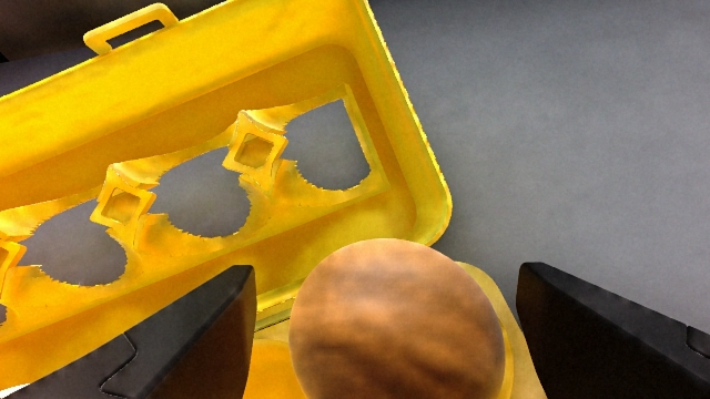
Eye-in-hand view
Operator: What distance is there between the surface at 446,318 and the surface at 276,159? Tell me briefly.
Robot: The distance is about 8.2cm.
Operator: Distance between the surface at 233,268 and the surface at 689,341 please
Tell me briefly.
Robot: approx 7.4cm
Operator: Give me the depth of the surface at 478,197. Tell me briefly.
Robot: 18.8cm, roughly.
Operator: What distance separates the surface at 137,79 from the camera? Tell me briefly.
Robot: Roughly 18.5cm.
Operator: Q: distance between the surface at 137,79 and the surface at 478,197? Tell me briefly.
Robot: Straight line: 11.9cm.
Operator: Need the closer of the surface at 689,341 and the surface at 117,176 to the camera. Tell me briefly.
Robot: The surface at 689,341 is nearer.
